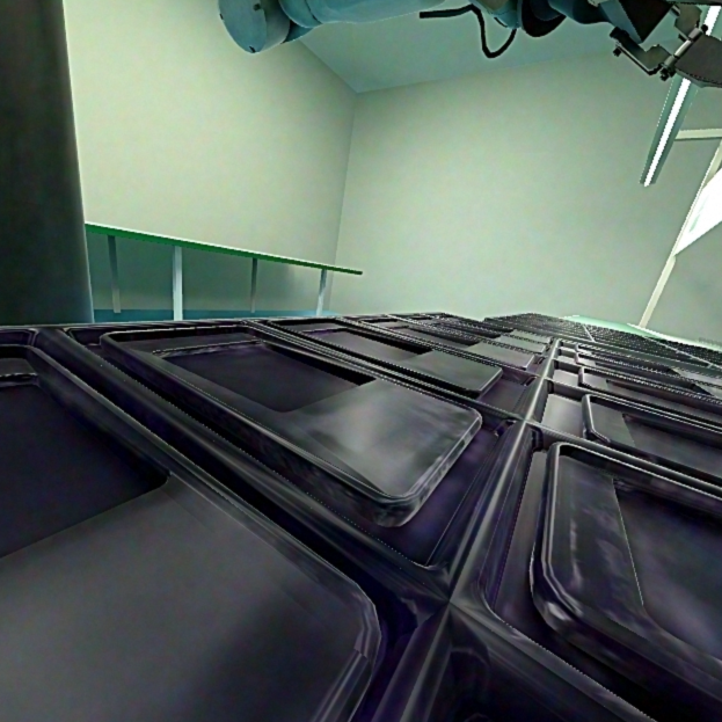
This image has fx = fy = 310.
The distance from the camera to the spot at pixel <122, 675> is 2.5 centimeters.
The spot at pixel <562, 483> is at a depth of 6.6 centimeters.
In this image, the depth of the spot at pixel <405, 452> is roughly 6.4 centimeters.
